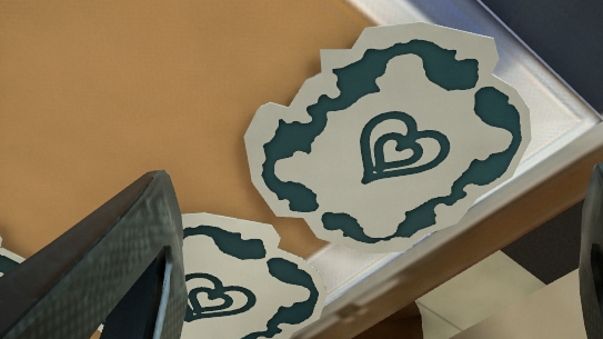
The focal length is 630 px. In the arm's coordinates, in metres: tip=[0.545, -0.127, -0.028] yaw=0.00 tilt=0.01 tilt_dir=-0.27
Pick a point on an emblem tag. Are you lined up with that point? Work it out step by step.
Emblem tag: pixel (423, 132)
Spot straight below the gripper: (371, 95)
Gap right in the image ≈ 0.011 m
Gap up in the image ≈ -0.010 m
Image right, in the arm's axes = (cos(yaw), sin(yaw)) = (cos(0.00), sin(0.00)) = (1.000, 0.000)
Image up, in the arm's axes = (-sin(yaw), cos(yaw)) = (0.000, 1.000)
Move = gap right × image right + gap up × image up = 0.011 × (1.000, 0.000) + (-0.010) × (0.000, 1.000) = (0.011, -0.010) m
New position = tip + move = (0.545, -0.127) + (0.011, -0.010) = (0.556, -0.137) m
Distance to move = √(0.011² + (-0.010)²) = 0.015 m
Lined up (within 0.02 m)? 0.015 < 0.02, so yes
